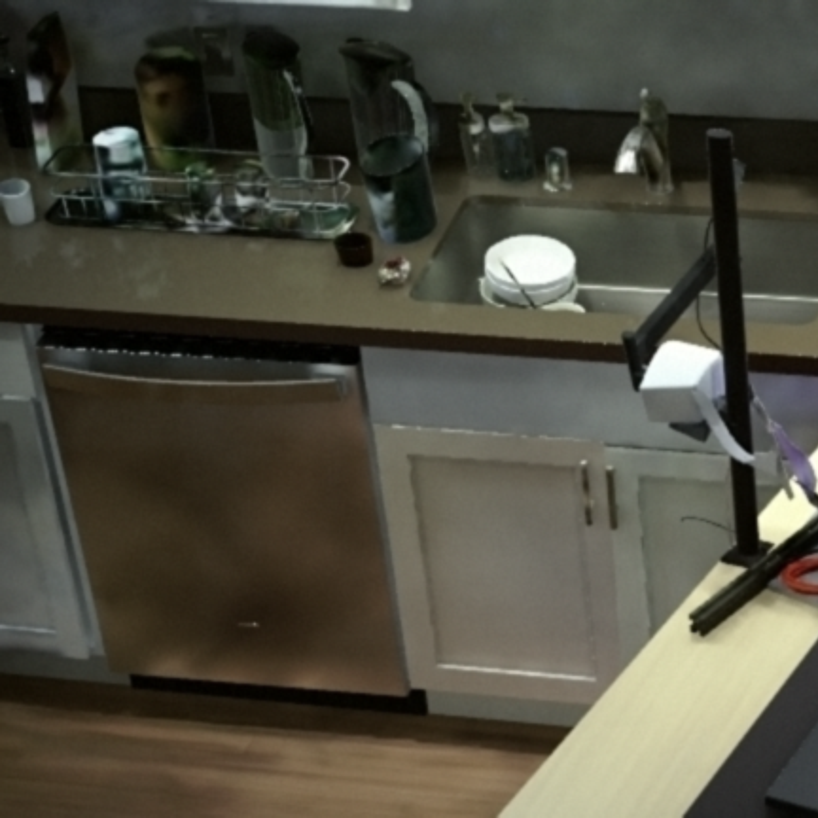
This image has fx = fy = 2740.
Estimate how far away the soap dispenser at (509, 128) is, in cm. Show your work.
Physical size ≈ 17.2 cm
Endpoints: (505, 92), (516, 181)
Size in pixels = √((516 - 505)² + (181 - 92)²) = 90 px
Distance = focal length · physical size / size in pixels = 2740 · 17.2 / 90 = 523.6 cm
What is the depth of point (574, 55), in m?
5.029
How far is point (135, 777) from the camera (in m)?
5.157
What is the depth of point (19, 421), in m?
4.949
